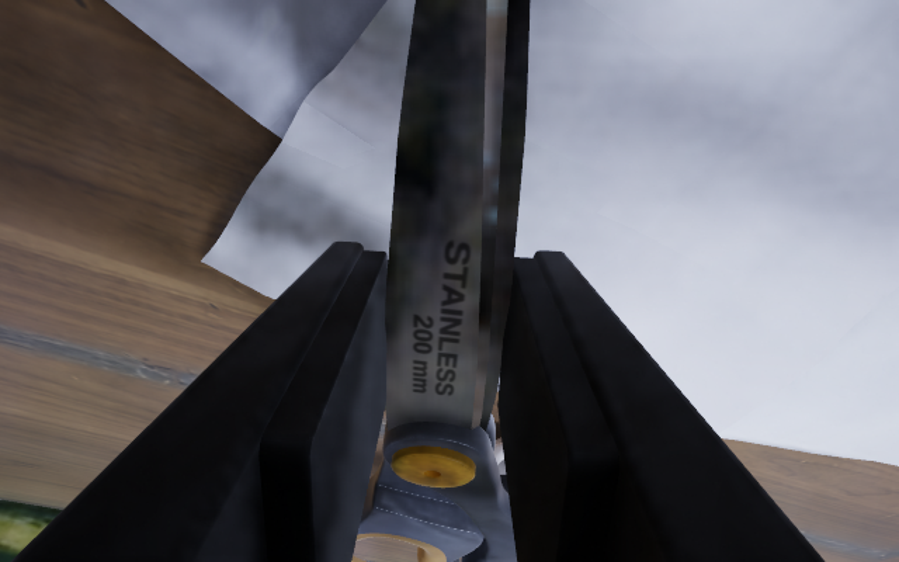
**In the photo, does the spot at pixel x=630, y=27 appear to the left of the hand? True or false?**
False

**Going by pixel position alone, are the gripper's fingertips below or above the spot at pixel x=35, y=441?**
Above

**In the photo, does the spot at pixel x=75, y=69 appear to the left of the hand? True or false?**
True

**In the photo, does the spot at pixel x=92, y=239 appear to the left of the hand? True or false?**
True

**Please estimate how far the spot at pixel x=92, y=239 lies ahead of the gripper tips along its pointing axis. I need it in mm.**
135

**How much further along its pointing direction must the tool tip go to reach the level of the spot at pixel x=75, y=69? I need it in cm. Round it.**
10

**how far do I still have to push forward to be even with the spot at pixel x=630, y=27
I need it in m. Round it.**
0.05

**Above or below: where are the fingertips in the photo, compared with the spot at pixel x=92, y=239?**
Below

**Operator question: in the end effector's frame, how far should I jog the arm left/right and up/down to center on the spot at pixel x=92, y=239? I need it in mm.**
137 to the left, 25 down

